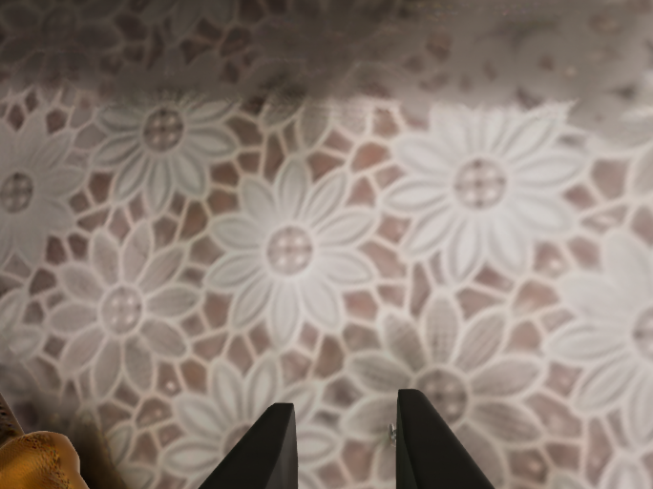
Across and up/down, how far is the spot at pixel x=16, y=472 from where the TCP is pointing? Left by 60 millimeters and down by 29 millimeters
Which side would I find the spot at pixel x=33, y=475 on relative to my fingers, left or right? Left
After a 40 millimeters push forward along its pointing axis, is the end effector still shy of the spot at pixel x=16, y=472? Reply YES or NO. NO
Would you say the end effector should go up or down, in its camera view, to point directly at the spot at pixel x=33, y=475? Down
